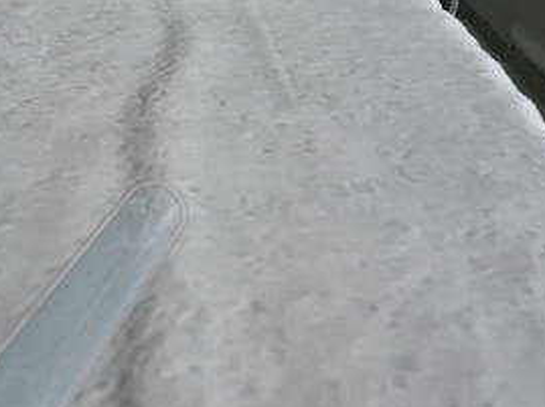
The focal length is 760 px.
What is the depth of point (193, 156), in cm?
16.0
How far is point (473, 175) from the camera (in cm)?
16.7
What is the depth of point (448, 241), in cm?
14.4
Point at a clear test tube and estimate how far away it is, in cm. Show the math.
Pixel: (71, 343)
Endpoints: (12, 326), (83, 384)
Size in pixels = sqrt((83 - 12)^2 + (384 - 326)^2) = 92 px
True size ≈ 1.2 cm
Depth = focal length * true size / size in pixels = 760 * 1.2 / 92 = 9.9 cm
